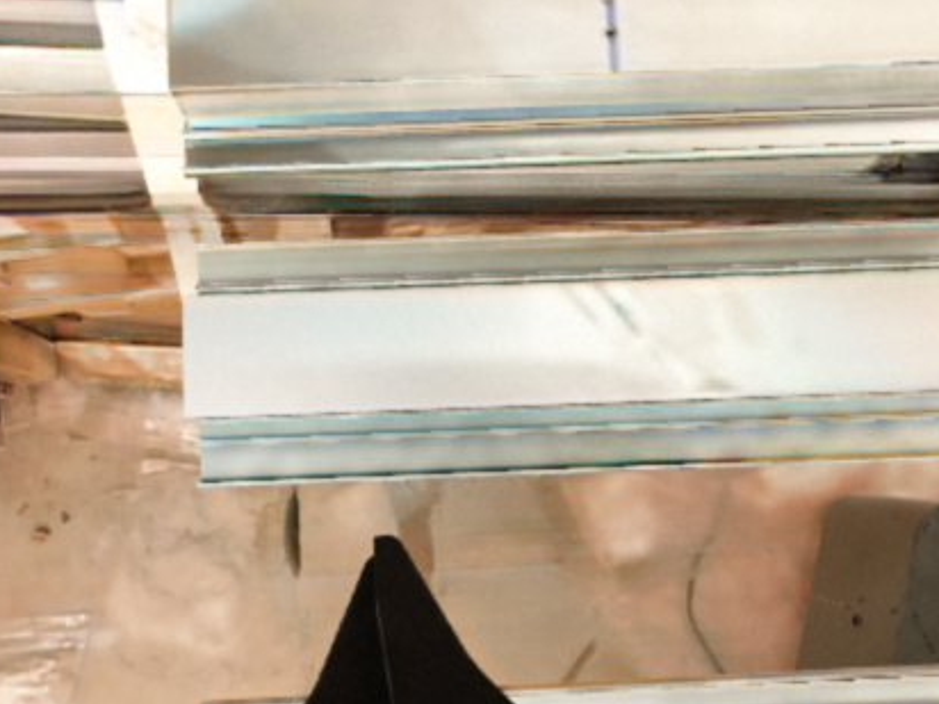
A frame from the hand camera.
The long white profile seen at (327, 386) closer than 270 mm to the fingertips? yep
Where is the surface at (853, 46) left-right relative to the gripper fingers, and how far? My estimate is 168 mm right.
Estimate how far the surface at (803, 3) sits to the left or right of the gripper tips. It's 152 mm right.
